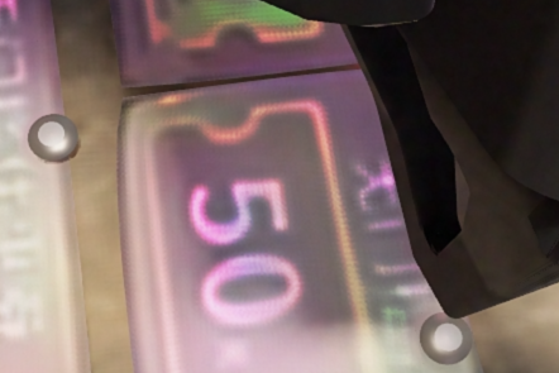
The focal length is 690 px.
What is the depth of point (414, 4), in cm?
2.1
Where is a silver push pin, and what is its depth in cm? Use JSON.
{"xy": [63, 133], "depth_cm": 14.6}
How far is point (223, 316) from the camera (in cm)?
14.0
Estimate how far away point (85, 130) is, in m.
0.151
